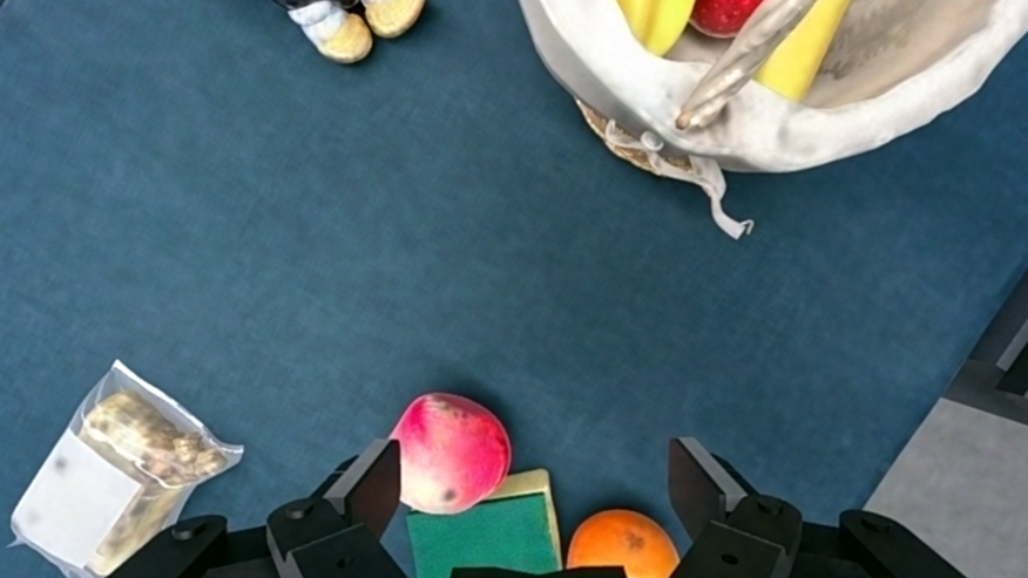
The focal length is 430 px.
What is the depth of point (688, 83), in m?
0.18
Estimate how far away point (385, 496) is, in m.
0.12
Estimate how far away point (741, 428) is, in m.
0.32
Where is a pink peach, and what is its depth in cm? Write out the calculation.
Location: (446, 475)
Endpoints: (440, 394), (462, 510)
Span in the image = √((462 - 440)² + (510 - 394)²) = 118 px
Physical span ≈ 6.7 cm
Depth = focal length × physical span / span in the image = 430 × 6.7 / 118 = 24.4 cm
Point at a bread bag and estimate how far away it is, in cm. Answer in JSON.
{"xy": [120, 487], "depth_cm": 27.6}
